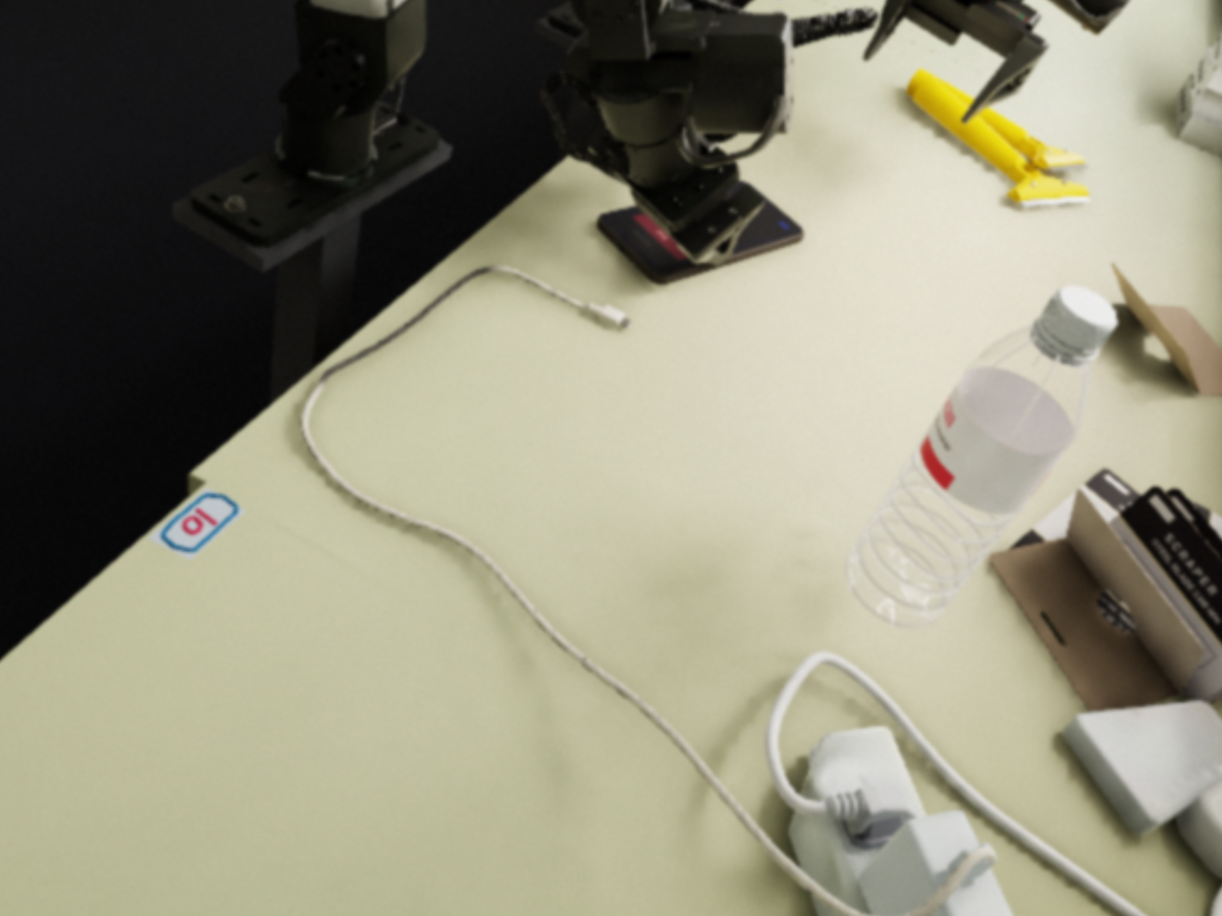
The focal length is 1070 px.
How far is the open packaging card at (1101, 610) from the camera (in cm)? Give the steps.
Actual size ≈ 7.3 cm
Endpoints: (1048, 650), (1148, 577)
Size in the image = sqrt((1148 - 1048)^2 + (650 - 577)^2) = 124 px
Distance = focal length * actual size / size in the image = 1070 * 7.3 / 124 = 63.0 cm
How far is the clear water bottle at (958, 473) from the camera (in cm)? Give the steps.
Actual size ≈ 6.3 cm
Endpoints: (916, 445), (1019, 513)
Size in the image = sqrt((1019 - 916)^2 + (513 - 445)^2) = 123 px
Distance = focal length * actual size / size in the image = 1070 * 6.3 / 123 = 54.8 cm
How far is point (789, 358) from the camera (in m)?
0.79
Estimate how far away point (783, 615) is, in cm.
61.0
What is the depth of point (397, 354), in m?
0.69
